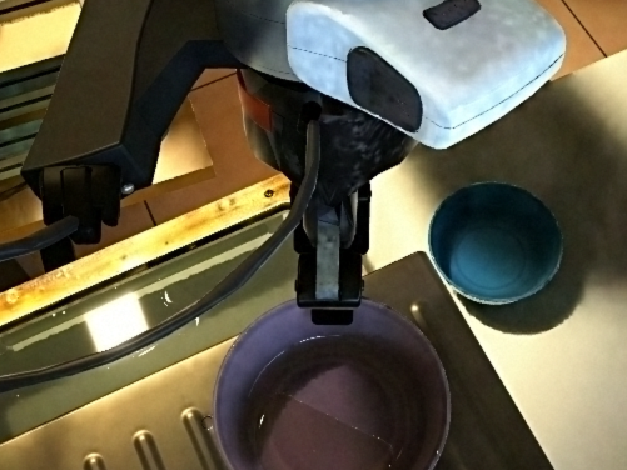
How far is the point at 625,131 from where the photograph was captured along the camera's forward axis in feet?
2.865

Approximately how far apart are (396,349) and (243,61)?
0.677ft

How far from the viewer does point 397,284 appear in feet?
1.750

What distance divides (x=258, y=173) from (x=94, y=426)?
1.468m

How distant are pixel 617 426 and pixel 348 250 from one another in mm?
428

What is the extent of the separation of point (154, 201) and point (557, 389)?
1.306m

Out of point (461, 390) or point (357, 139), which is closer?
point (357, 139)

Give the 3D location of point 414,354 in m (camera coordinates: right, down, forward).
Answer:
(0.052, 0.061, 0.467)

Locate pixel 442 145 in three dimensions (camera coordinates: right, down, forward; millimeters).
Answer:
(41, -29, 289)

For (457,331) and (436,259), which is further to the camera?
(436,259)

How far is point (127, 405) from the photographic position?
509mm

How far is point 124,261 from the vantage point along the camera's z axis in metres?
0.756

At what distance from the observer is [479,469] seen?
48.4cm

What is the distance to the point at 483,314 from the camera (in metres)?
0.796

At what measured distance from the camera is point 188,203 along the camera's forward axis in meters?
1.929

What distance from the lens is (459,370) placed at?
50.7 centimetres

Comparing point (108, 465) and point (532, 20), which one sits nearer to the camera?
point (532, 20)

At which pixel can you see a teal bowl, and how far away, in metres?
(489, 236), 0.824 metres
